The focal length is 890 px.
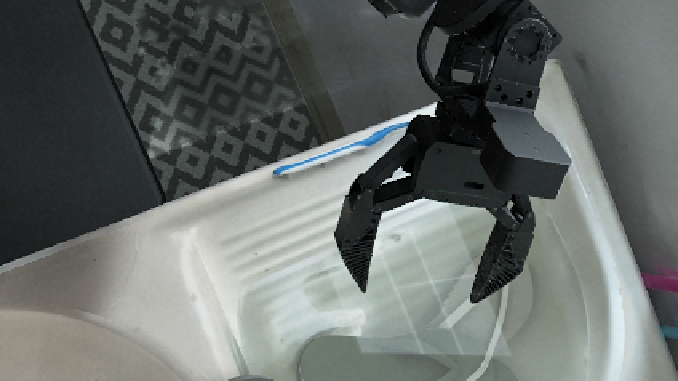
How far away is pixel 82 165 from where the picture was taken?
1.456m

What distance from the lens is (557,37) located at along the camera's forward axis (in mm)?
600

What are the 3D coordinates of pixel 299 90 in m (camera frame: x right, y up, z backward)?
(-0.080, 0.210, -1.902)

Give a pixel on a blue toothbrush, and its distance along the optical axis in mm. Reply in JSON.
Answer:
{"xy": [378, 138], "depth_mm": 964}

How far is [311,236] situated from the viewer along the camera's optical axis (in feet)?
3.233

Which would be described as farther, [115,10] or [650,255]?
[115,10]

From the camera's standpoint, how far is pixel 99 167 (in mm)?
1463

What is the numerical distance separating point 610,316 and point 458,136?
0.519 meters

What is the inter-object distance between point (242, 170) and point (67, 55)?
1.523 feet

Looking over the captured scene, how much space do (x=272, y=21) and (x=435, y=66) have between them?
577 mm

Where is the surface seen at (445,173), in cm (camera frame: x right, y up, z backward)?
(7.9, 1.3, -65.3)

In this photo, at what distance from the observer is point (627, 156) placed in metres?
1.072

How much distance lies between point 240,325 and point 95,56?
0.697m

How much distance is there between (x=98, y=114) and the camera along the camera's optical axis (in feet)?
4.841

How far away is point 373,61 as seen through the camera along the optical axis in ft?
5.432

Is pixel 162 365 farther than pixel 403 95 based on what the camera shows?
No

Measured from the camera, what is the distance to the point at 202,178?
181.4cm

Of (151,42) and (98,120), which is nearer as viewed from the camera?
(98,120)
